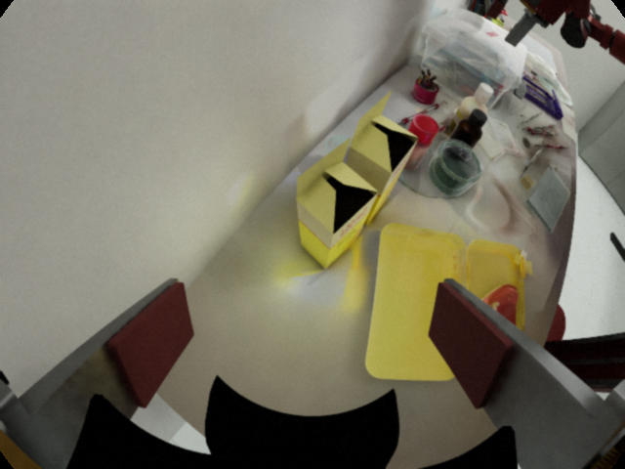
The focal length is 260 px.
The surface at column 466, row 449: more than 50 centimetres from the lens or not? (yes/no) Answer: No.
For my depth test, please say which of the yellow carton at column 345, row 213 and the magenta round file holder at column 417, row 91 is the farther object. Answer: The magenta round file holder.
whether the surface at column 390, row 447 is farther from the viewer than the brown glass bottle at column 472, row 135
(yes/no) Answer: No.
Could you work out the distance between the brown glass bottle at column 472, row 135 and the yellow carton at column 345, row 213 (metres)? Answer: Around 0.251 metres.
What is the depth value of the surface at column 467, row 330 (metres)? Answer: Around 0.064 metres.
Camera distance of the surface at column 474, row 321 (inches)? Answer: Around 2.4 inches.
